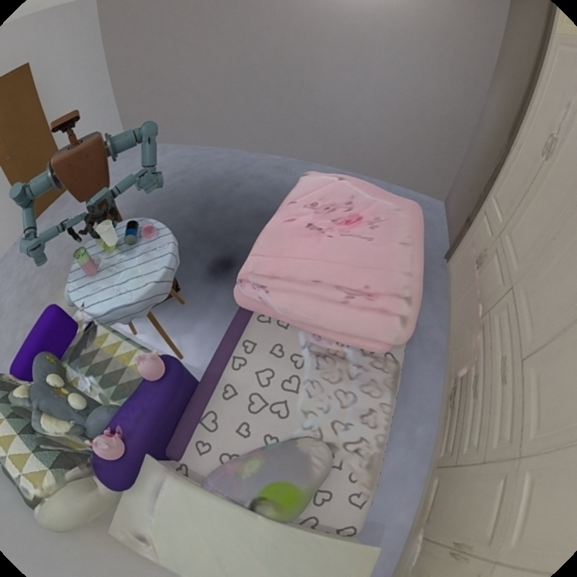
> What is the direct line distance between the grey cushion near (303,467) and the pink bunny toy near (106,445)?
28.2 in
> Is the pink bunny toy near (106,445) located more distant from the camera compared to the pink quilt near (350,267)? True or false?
false
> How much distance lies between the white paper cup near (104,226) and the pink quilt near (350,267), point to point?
44.9 in
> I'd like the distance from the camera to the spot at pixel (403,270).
49.4 in
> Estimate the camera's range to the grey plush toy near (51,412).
27.8 in
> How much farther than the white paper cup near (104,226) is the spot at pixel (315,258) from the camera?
17.3 in
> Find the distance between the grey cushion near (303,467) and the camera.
34.5 in
